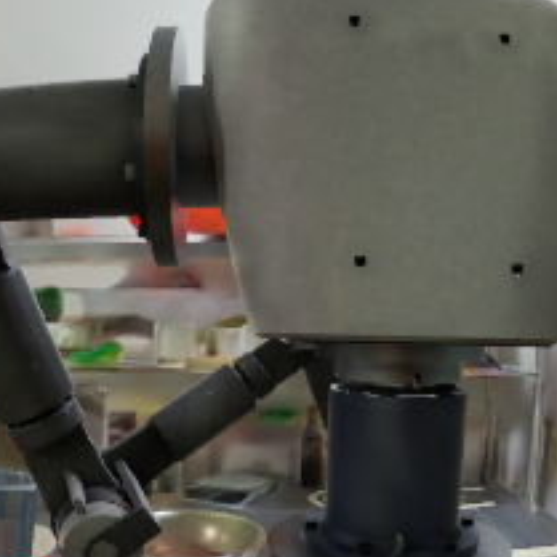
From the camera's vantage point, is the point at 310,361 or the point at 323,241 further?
the point at 310,361

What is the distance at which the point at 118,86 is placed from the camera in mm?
408

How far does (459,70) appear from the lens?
366mm

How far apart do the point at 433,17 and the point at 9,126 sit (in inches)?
11.03

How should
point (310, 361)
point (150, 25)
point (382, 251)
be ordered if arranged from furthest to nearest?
point (150, 25), point (310, 361), point (382, 251)

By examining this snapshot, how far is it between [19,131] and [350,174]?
0.215 m

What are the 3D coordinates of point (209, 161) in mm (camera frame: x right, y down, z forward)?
(-44, -77, 408)

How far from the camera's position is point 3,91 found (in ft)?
1.332

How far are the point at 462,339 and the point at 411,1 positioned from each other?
0.210m

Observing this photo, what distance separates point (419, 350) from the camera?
0.387 metres

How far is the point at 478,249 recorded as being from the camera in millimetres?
361

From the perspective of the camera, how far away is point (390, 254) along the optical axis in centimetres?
35.8

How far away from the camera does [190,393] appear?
25.64 inches

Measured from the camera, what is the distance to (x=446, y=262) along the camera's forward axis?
14.16 inches

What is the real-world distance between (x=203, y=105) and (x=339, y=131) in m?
0.101

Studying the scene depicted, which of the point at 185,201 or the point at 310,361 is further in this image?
the point at 310,361

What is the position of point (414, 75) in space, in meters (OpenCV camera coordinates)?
(0.082, -0.123, 0.364)
